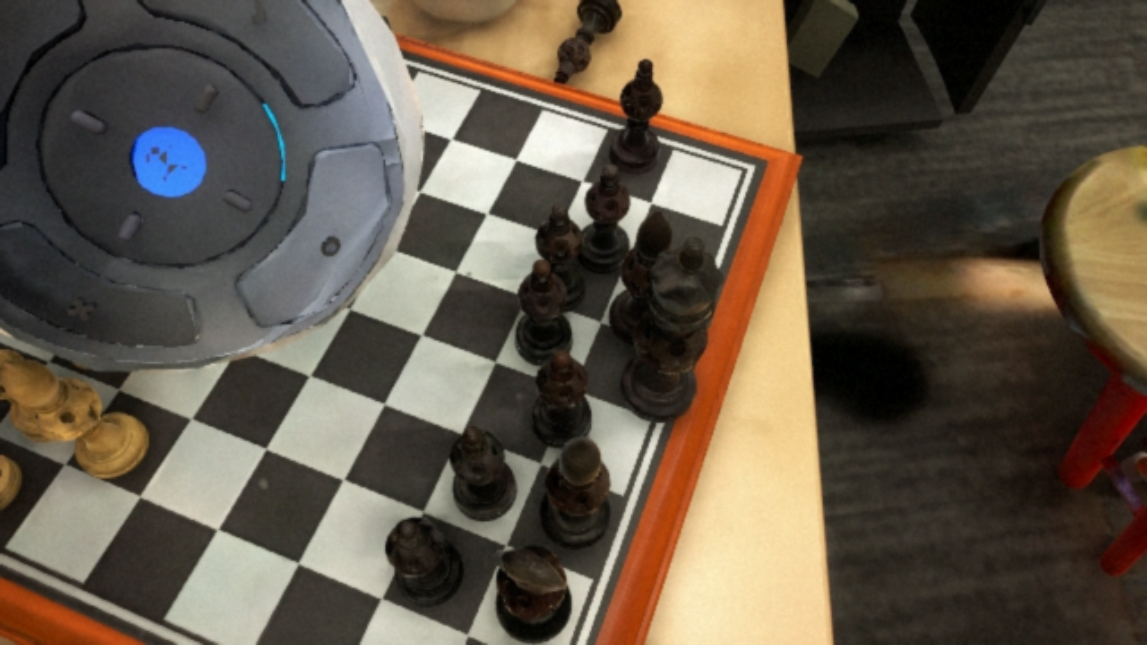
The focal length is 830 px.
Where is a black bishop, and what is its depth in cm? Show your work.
Pixel: (567, 507)
Endpoints: (544, 493), (608, 493)
Size in pixels = 608 - 544 = 64 px
Real size: about 2.5 cm
Depth = focal length * real size / size in pixels = 830 * 2.5 / 64 = 32.4 cm
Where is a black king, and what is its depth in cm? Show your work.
Pixel: (662, 361)
Endpoints: (638, 320), (707, 338)
Size in pixels = sqrt((707 - 638)^2 + (338 - 320)^2) = 71 px
Real size: about 3.0 cm
Depth = focal length * real size / size in pixels = 830 * 3.0 / 71 = 35.1 cm
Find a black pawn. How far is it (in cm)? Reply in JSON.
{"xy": [594, 251], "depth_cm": 41.9}
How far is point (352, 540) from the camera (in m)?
0.358
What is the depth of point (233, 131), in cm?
12.1
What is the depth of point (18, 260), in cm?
11.5
